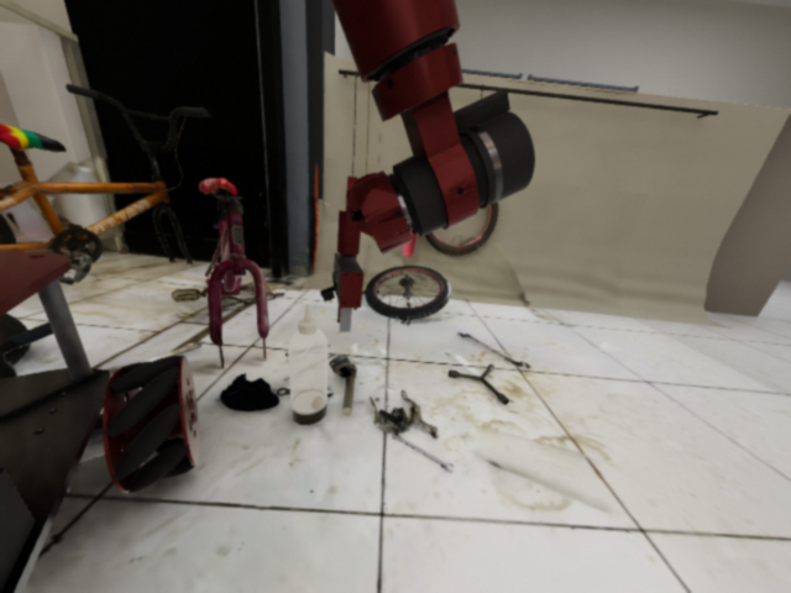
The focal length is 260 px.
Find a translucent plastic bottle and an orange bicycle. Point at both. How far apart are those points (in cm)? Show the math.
Translucent plastic bottle: pixel (307, 386), depth ≈ 48.4 cm
Orange bicycle: pixel (62, 239), depth ≈ 89.1 cm
Offset in the image plane ≈ 105.8 cm
Depth offset = 89.1 − 48.4 = 40.7 cm
Distance = √(offset in the image plane² + depth offset²) = √(105.8² + 40.7²) = 113.4 cm
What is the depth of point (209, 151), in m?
1.34
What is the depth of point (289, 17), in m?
1.08
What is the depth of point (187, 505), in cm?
37.2
